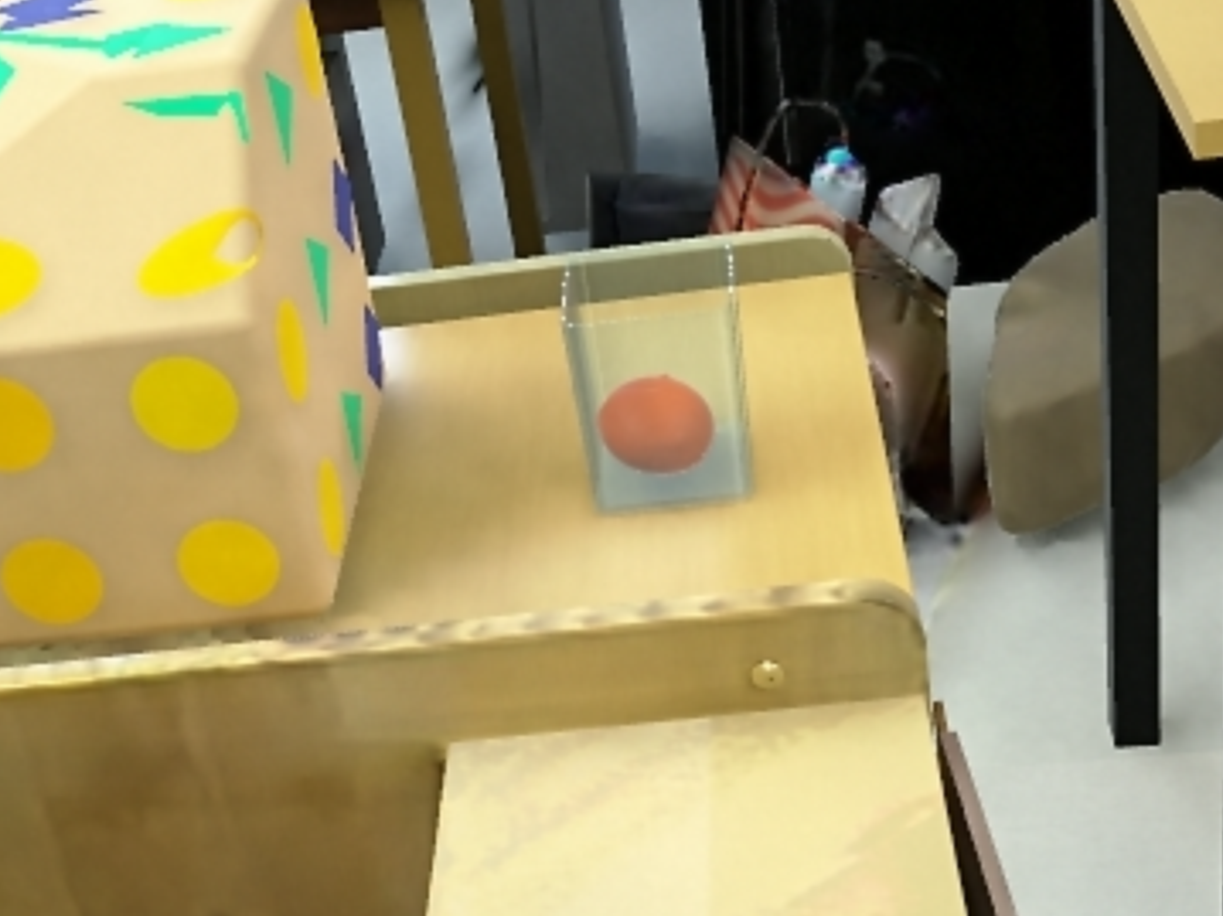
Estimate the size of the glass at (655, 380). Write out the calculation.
Actual size ~ 9.6 cm
Endpoints: (643, 245), (668, 510)
Size in the image = sqrt((668 - 643)**2 + (510 - 245)**2) = 266 px
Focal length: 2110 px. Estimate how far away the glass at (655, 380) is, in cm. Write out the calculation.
Depth = focal length * actual size / size in the image = 2110 * 9.6 / 266 = 76.2 cm
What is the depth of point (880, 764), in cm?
64.0
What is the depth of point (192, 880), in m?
0.715
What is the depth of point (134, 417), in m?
0.673
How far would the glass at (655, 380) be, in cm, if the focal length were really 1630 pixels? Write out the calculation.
Depth = focal length * actual size / size in the image = 1630 * 9.6 / 266 = 58.8 cm
